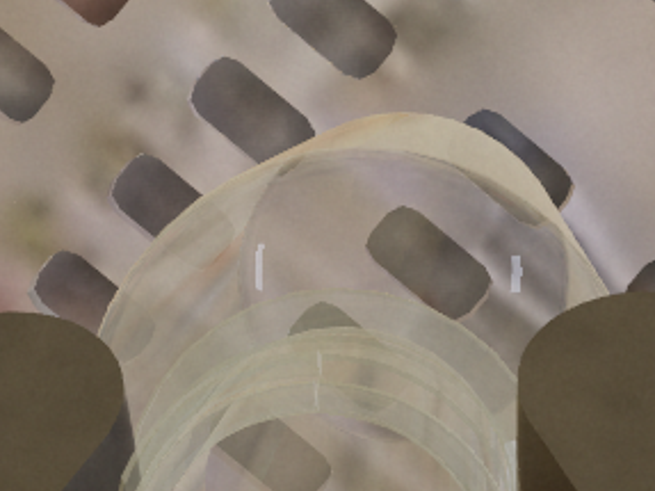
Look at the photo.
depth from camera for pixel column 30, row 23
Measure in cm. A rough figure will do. 31 centimeters
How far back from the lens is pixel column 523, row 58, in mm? 309 millimeters
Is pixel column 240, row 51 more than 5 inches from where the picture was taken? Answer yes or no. Yes
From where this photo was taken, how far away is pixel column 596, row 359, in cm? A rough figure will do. 12 centimeters
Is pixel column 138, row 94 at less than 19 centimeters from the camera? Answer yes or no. No
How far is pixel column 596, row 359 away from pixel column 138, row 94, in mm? 205 millimeters
